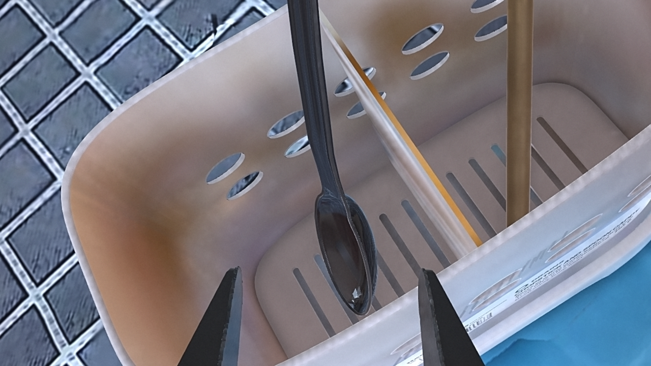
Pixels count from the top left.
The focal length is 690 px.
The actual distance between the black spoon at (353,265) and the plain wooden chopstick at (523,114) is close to 86 mm.
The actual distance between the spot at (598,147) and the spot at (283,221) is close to 121 mm.
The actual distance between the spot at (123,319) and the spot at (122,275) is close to 17 mm.
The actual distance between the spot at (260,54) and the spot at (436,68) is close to 72 mm.
